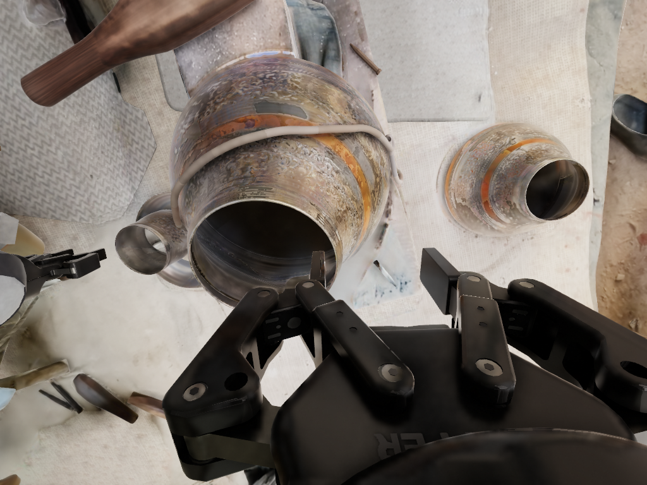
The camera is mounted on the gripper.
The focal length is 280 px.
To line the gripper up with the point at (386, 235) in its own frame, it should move 6cm to the right and 7cm down.
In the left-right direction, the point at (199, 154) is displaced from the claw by 13cm to the left.
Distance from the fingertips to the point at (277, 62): 21cm.
